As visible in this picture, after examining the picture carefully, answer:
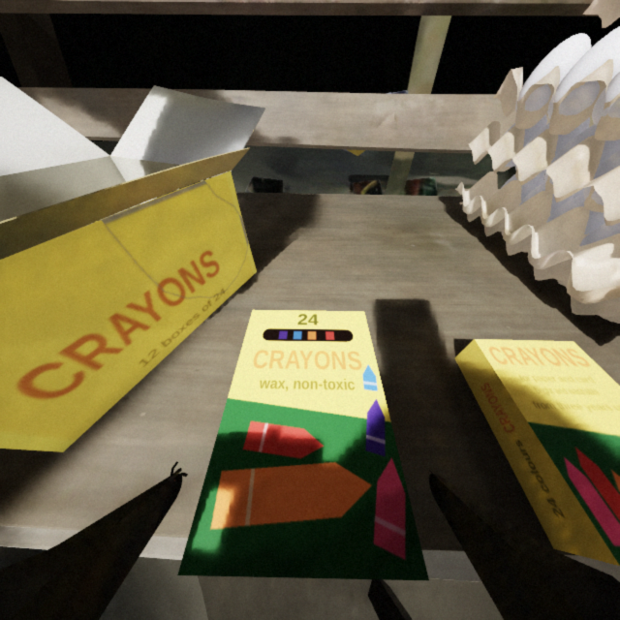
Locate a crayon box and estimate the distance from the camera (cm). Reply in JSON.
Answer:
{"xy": [309, 388], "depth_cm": 8.2}

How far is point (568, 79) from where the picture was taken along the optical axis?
0.16 m

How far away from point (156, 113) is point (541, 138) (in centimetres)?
38.1

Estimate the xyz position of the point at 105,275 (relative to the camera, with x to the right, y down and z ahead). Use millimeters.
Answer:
(-108, -18, 97)

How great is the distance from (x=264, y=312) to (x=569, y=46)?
1.175ft

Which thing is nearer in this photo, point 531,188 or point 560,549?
point 560,549

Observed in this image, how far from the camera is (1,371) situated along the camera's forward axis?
0.08 metres

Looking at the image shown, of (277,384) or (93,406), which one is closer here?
(277,384)

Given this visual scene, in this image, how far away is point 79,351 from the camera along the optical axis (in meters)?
0.10

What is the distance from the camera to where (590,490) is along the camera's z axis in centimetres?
7.9

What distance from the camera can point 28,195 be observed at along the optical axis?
0.14 metres

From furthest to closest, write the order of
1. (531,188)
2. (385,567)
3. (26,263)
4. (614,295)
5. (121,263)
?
(531,188) → (614,295) → (121,263) → (26,263) → (385,567)

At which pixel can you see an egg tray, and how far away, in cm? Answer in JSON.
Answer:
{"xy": [560, 236], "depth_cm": 18.2}

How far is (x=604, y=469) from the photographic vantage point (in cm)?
8.4

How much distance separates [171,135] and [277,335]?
0.706 feet

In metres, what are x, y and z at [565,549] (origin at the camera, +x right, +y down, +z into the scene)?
(0.113, 0.106, 0.081)

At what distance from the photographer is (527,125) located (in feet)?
0.66

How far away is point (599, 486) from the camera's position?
80mm

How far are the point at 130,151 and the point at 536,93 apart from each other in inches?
15.76
